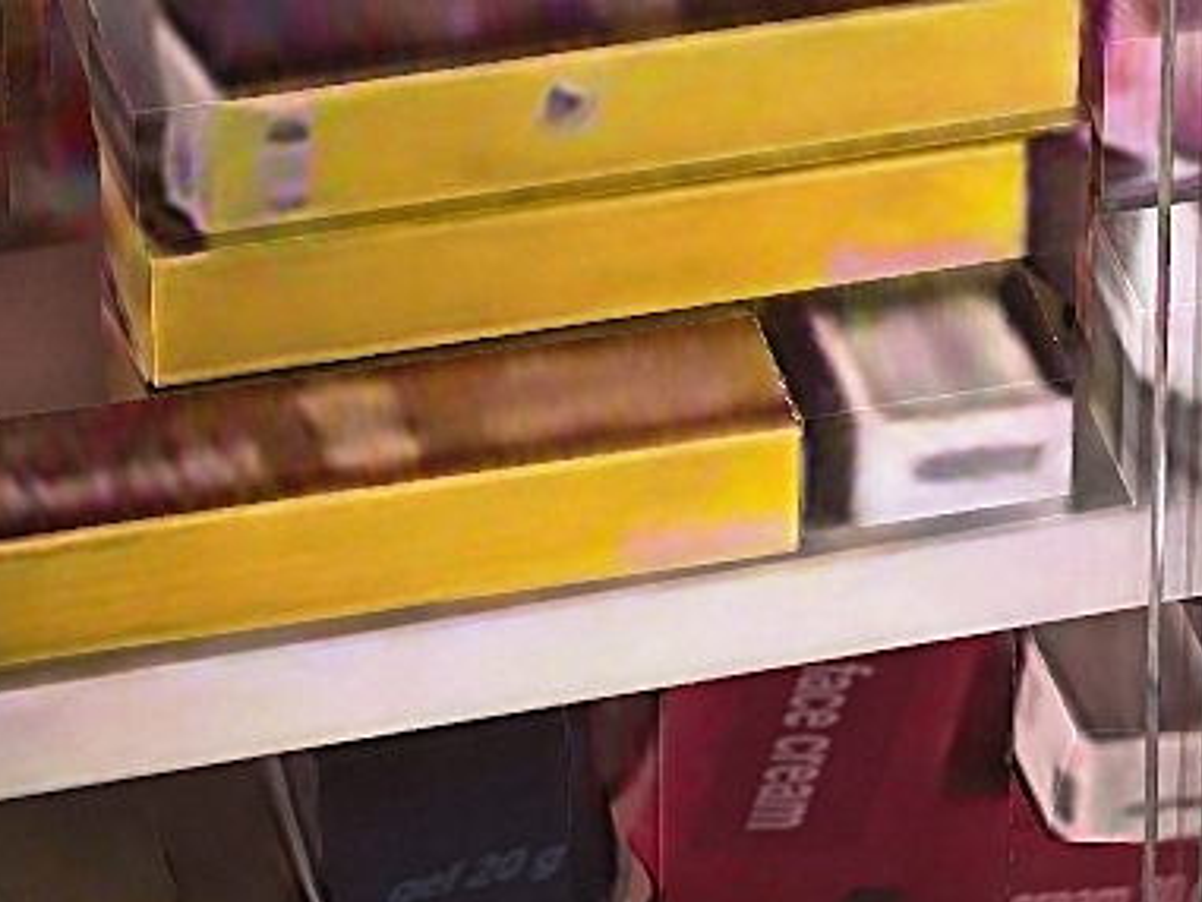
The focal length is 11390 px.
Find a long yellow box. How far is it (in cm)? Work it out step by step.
Location: (720, 462)
Edge pixels: (362, 369), (396, 608)
Size in the image = sqrt((396 - 362)**2 + (608 - 369)**2) = 241 px
Real size ~ 3.8 cm
Distance from the camera = focal length * real size / size in the image = 11390 * 3.8 / 241 = 179.6 cm
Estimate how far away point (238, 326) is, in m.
1.74
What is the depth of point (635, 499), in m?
1.74
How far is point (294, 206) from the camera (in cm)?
173.2
